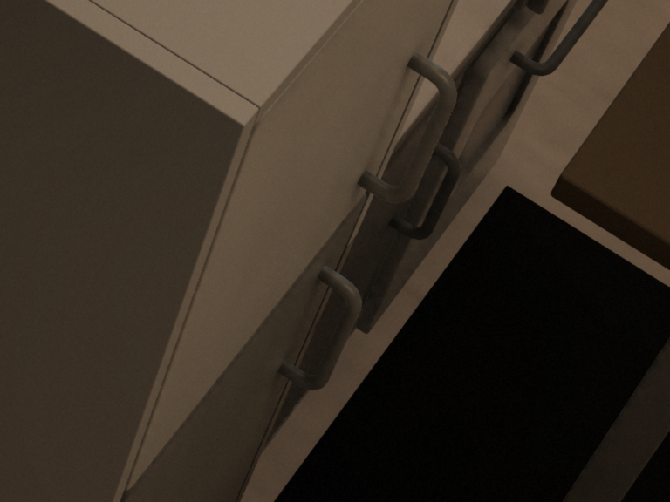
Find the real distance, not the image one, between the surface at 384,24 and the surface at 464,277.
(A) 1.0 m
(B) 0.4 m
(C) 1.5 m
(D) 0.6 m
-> (A)
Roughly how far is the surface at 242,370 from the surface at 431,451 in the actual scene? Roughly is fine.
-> 0.6 m
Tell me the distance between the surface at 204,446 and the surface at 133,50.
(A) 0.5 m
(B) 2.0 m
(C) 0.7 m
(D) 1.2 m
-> (A)
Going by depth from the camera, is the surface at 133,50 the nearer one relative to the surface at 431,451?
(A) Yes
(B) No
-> (A)
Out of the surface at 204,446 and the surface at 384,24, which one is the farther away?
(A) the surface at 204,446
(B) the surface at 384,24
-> (A)
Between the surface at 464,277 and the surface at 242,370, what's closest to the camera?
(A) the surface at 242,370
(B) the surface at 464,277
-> (A)
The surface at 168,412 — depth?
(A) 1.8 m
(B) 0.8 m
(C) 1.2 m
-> (C)
